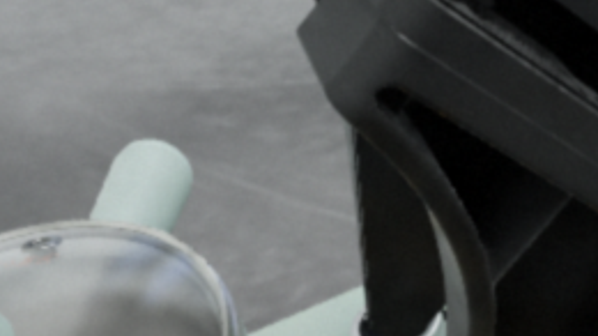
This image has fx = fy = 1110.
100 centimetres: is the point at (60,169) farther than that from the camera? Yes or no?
No
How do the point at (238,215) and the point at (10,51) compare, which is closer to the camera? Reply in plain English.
Closer: the point at (238,215)
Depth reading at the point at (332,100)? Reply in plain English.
Estimated at 12.9 centimetres.
